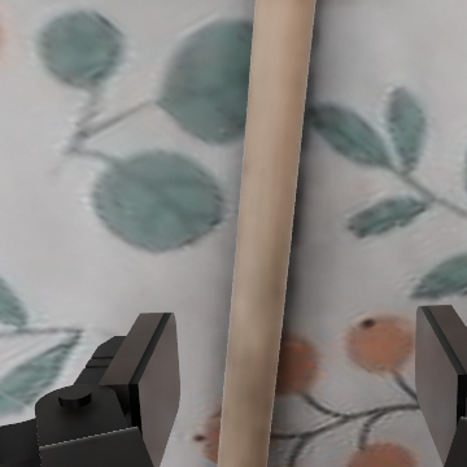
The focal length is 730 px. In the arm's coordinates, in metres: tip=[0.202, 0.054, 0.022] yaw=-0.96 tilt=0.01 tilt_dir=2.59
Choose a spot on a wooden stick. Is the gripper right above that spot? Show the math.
Wooden stick: pixel (288, 66)
Going straight down, the gripper lands at: (296, 268)
Offset right in the picture ≈ 0.000 m
Offset up in the picture ≈ 0.059 m
Picture right, in the arm's axes = (cos(yaw), sin(yaw)) = (cos(-0.96), sin(-0.96)) = (0.574, -0.819)
Picture up, in the arm's axes = (-sin(yaw), cos(yaw)) = (0.819, 0.574)
Move = offset right × picture right + offset up × picture up = 0.000 × (0.574, -0.819) + 0.059 × (0.819, 0.574) = (0.048, 0.034) m
New position = tip + move = (0.202, 0.054) + (0.048, 0.034) = (0.250, 0.088) m
Length of the move = √(0.048² + 0.034²) = 0.059 m
Lined up (within 0.02 m)? 0.059 ≥ 0.02, so no
